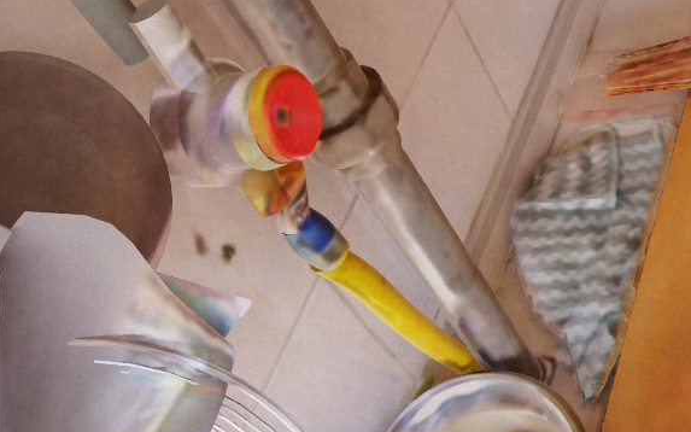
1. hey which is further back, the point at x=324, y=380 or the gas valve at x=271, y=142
point at x=324, y=380
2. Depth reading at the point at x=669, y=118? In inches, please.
29.9
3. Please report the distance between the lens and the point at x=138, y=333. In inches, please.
11.1
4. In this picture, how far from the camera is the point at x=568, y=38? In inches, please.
32.9
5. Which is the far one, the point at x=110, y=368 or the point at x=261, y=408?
point at x=261, y=408
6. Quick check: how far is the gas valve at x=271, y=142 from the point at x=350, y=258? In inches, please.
5.2
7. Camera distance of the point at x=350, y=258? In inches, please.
18.7
